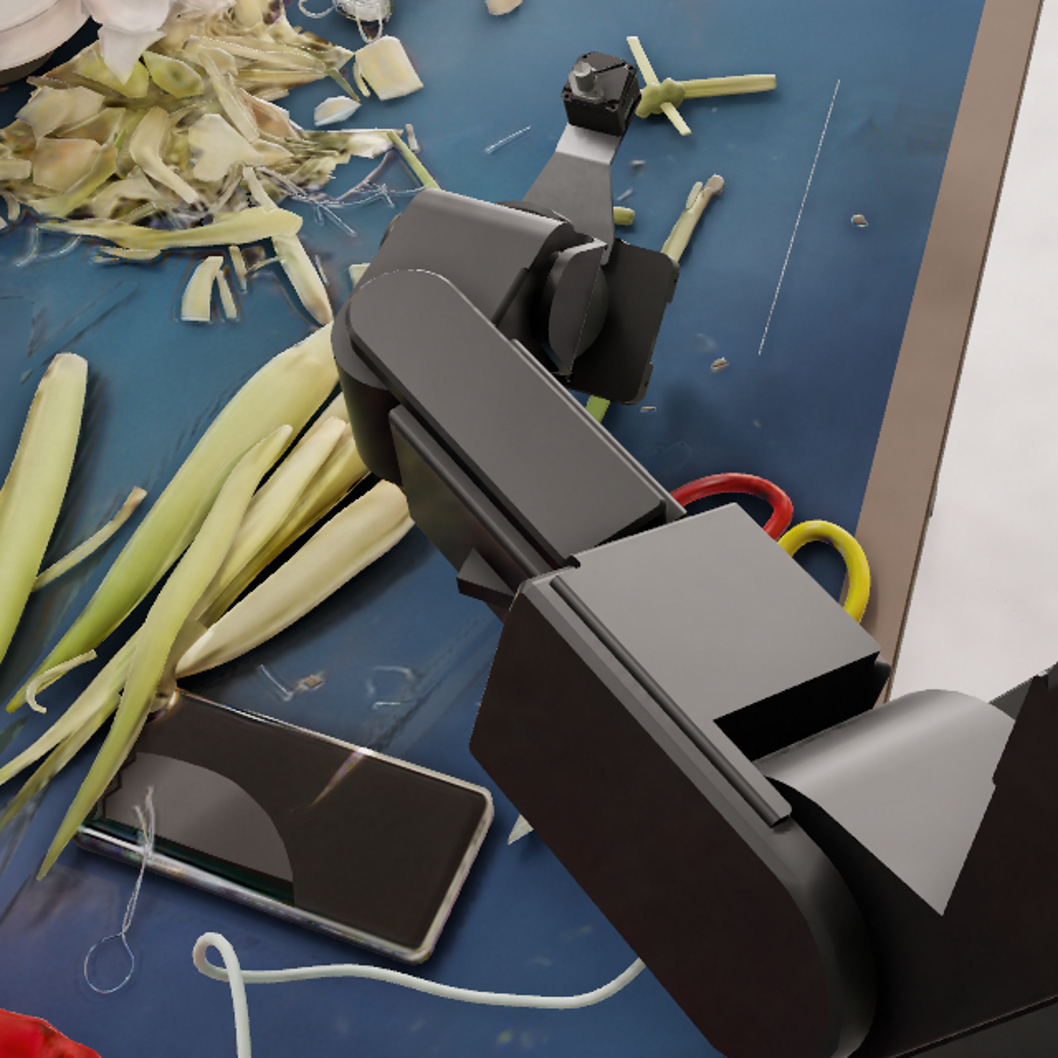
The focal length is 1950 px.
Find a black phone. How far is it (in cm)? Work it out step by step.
Location: (323, 799)
Edges: (124, 761), (464, 882)
Size in pixels = sqrt((464 - 124)^2 + (882 - 761)^2) = 361 px
Actual size: about 16.0 cm
Depth = focal length * actual size / size in pixels = 1950 * 16.0 / 361 = 86.4 cm
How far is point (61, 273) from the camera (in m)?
1.012
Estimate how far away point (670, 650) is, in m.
0.589
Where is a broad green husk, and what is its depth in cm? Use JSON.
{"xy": [17, 506], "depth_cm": 90.8}
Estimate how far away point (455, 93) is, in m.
1.066
